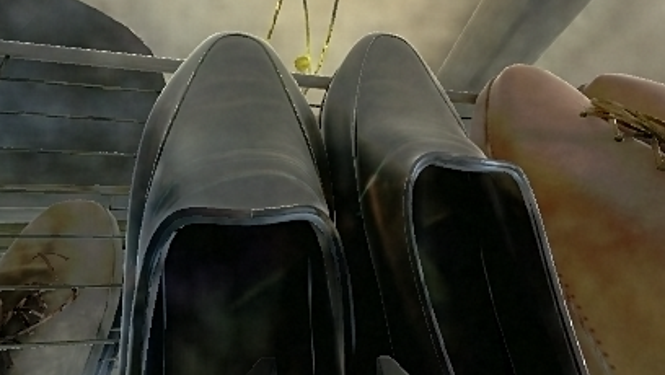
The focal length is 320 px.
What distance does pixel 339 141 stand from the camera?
0.20 m

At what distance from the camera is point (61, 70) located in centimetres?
34.5

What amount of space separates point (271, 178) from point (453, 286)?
0.12 meters

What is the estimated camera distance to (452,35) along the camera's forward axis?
1.837 feet

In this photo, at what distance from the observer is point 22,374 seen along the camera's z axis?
227 mm

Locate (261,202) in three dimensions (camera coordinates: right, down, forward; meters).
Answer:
(-0.024, 0.005, 0.107)

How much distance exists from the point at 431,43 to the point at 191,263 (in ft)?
1.83

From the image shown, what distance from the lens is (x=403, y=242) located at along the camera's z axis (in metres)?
0.12

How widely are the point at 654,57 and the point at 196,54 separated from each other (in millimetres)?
490

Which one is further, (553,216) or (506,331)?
(553,216)

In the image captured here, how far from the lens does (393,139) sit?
156 millimetres

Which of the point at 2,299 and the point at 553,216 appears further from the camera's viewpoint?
the point at 2,299

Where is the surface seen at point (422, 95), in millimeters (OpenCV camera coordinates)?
(60, -61, 219)

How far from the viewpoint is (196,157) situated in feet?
0.42

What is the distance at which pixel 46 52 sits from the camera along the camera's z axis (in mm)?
228

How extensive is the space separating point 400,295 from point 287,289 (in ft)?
0.20
